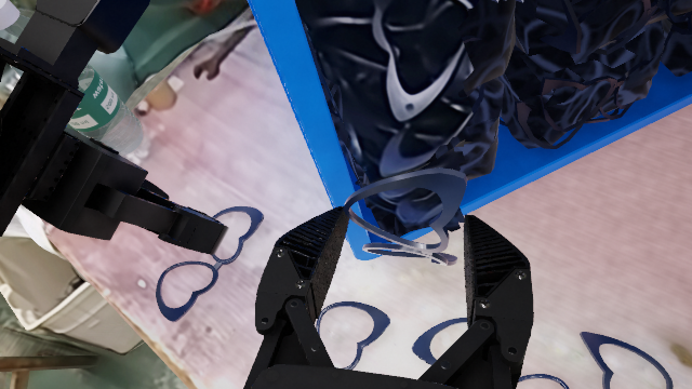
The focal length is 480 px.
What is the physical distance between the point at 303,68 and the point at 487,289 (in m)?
0.14

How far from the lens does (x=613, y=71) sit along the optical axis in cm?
41.8

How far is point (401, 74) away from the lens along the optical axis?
0.28m

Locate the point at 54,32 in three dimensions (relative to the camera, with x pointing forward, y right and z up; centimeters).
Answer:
(27.1, -16.6, 9.2)

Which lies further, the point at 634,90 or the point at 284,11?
the point at 634,90

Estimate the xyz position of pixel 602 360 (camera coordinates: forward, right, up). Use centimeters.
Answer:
(37.5, 20.2, -13.0)

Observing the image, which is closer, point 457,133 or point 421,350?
point 457,133

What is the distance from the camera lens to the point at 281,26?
229mm

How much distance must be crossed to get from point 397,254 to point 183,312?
0.789 ft

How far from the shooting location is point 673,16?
1.235ft

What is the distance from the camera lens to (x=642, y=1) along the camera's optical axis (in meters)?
0.35

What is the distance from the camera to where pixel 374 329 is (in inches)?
16.59

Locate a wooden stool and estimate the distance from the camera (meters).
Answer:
[20, 376], 1.064 meters

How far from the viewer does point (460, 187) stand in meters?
0.22

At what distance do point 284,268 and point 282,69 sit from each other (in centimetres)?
10.3

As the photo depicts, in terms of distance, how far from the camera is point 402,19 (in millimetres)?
264

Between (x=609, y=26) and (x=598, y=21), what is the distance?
0.065 feet

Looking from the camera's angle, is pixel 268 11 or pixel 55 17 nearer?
pixel 268 11
